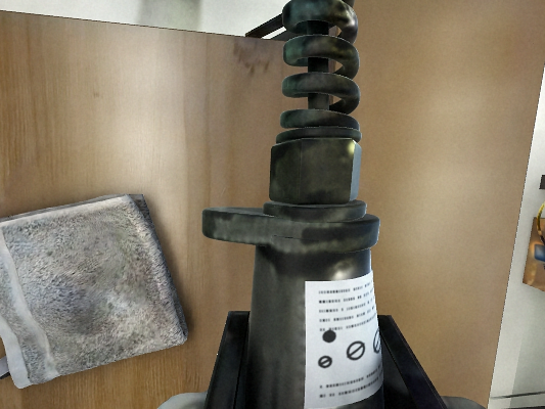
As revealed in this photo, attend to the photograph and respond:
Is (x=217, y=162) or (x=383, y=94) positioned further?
(x=217, y=162)

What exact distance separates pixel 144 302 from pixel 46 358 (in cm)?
11.7

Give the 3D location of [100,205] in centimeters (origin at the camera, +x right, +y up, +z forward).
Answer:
(-16.1, 0.0, 24.7)

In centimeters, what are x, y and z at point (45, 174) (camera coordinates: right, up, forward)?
(-22.9, 3.0, 26.7)

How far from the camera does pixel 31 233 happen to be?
255 millimetres

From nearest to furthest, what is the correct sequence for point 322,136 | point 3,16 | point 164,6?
point 322,136, point 3,16, point 164,6

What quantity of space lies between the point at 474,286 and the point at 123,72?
362 millimetres

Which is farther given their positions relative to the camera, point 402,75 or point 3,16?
point 3,16

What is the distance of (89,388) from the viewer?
30.2cm

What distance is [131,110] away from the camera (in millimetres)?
267

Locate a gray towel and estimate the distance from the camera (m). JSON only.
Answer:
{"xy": [63, 268], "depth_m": 0.262}

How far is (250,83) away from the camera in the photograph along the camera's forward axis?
10.85 inches

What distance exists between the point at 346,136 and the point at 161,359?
345 millimetres

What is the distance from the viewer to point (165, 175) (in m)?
0.279

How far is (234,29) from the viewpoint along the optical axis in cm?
91.6

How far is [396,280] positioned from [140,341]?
0.857 ft

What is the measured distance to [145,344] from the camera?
277 millimetres

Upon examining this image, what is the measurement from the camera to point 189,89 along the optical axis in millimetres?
270
